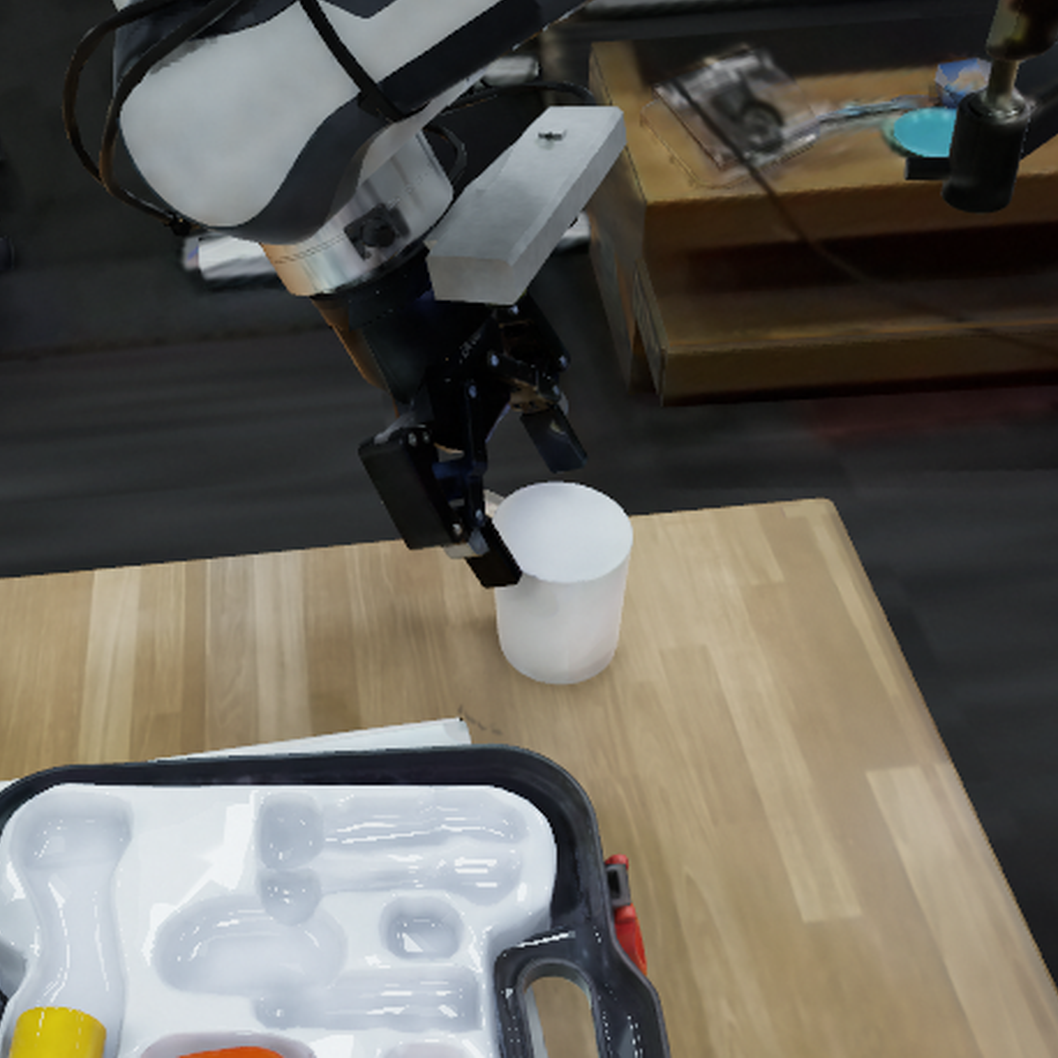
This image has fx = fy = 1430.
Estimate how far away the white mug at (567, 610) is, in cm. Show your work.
Actual size ≈ 10.6 cm
Edges: (555, 482), (575, 683)
Apparent size = sqrt((575 - 555)^2 + (683 - 482)^2) = 202 px
Depth = focal length * actual size / apparent size = 1430 * 10.6 / 202 = 75.0 cm
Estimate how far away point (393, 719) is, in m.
0.744
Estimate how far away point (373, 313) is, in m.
0.636
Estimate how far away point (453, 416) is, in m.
0.665
